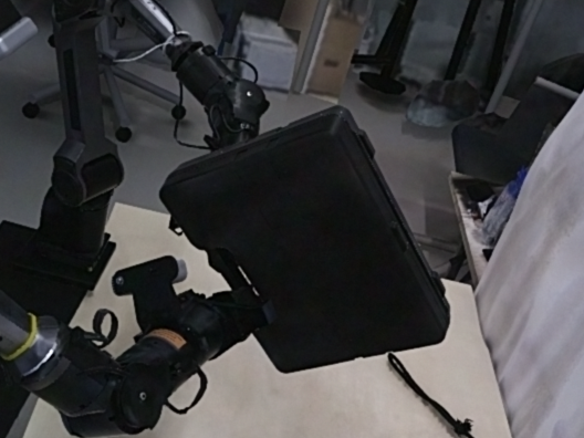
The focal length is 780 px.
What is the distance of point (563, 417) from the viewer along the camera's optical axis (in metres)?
1.089

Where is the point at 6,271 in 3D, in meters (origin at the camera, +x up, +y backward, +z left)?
(-0.080, -1.196, 0.434)

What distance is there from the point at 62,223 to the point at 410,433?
61.1cm

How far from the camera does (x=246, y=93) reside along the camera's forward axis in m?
0.969

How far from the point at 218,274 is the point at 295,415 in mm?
324

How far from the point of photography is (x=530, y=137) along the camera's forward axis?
2.387 meters

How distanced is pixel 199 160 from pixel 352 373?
1.850 ft

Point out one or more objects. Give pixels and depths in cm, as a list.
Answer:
- black cord [413, 385]: 122.6 cm
- black case [346, 268]: 77.9 cm

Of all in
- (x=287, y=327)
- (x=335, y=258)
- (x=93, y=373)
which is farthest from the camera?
(x=287, y=327)

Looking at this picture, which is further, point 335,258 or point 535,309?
point 535,309

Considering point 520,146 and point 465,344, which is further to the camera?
point 520,146

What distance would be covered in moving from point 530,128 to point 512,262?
1.143 m

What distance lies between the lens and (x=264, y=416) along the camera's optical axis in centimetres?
110.9

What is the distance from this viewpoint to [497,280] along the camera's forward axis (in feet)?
4.575

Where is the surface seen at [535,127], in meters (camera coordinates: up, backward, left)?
(0.278, -2.368, -0.745)

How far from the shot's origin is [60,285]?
3.939 ft

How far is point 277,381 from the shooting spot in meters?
1.175

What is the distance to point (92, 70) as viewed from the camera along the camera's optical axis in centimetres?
110.3
